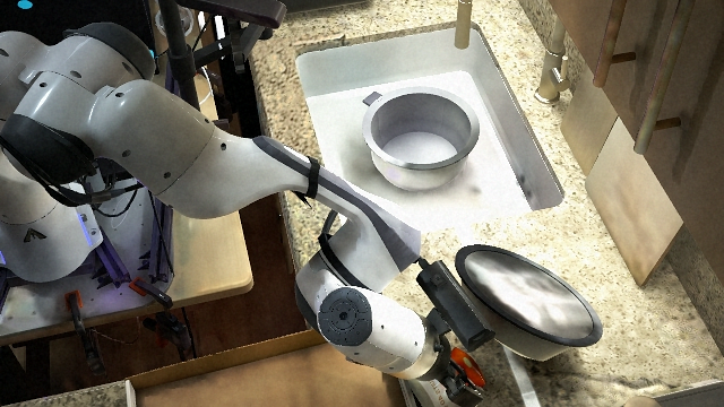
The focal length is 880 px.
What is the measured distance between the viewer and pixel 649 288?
145.1 centimetres

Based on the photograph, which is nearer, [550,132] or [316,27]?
[550,132]

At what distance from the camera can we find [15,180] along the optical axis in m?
1.35

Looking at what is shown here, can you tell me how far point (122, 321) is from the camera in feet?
7.30

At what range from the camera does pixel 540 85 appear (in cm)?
172.9

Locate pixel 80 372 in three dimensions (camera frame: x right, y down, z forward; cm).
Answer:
(-74.8, 45.0, 234.2)

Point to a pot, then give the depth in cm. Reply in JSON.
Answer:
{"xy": [399, 127], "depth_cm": 188.2}

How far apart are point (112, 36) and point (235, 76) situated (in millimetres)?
1531

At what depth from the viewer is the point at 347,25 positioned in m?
1.91

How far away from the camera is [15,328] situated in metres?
1.51

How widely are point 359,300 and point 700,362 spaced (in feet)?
2.09

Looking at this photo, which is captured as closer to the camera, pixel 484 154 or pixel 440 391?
pixel 440 391

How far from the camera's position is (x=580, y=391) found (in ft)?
4.37

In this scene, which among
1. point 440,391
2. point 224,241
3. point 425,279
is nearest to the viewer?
point 425,279

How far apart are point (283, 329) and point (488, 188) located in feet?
2.85

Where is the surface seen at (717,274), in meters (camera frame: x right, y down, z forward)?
(0.303, 0.060, 0.750)

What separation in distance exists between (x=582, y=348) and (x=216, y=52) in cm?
77.4

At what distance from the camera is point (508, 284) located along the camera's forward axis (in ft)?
4.19
